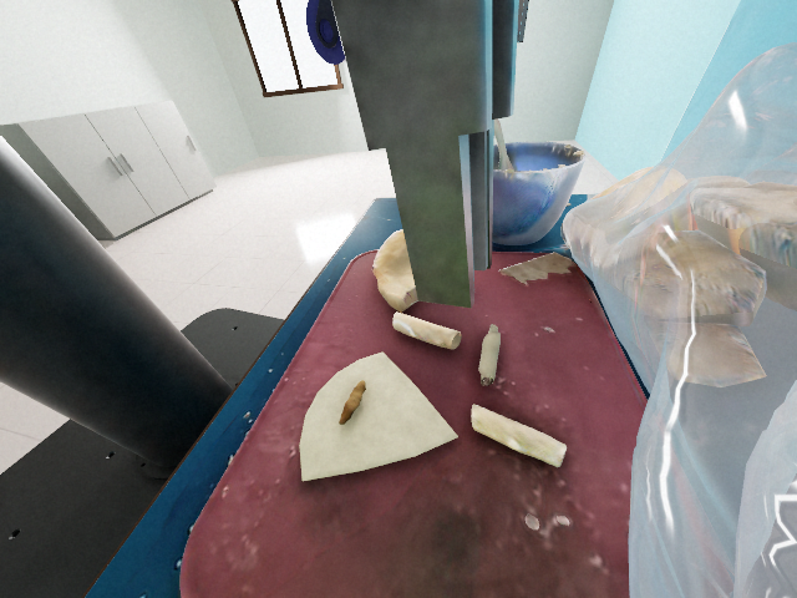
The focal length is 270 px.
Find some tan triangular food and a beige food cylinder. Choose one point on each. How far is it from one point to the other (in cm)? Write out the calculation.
Tan triangular food: at (405, 302), depth ≈ 19.3 cm
Beige food cylinder: at (431, 330), depth ≈ 16.7 cm
Difference across the image ≈ 2.3 cm
Depth difference = 19.3 - 16.7 = 2.6 cm
Total distance = sqrt(difference across the image^2 + depth difference^2) = sqrt(2.3^2 + 2.6^2) = 3.5 cm
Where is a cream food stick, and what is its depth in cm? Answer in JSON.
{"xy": [502, 430], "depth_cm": 11.9}
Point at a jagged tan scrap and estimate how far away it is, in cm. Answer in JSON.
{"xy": [536, 264], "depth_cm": 22.3}
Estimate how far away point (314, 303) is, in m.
0.224
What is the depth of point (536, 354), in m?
0.160
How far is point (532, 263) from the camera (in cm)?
22.5
